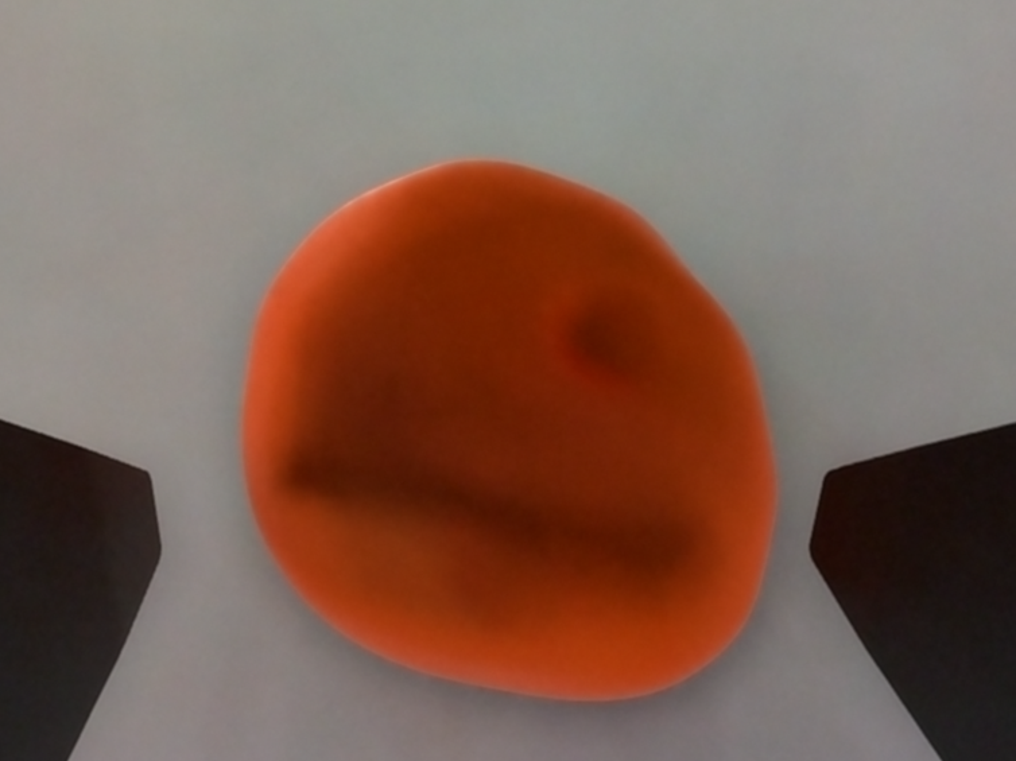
Give me the width of the orange, please. I need it in millimetres. Answer in a sentence.
Answer: Side to side, the width of the orange is about 68 millimeters.
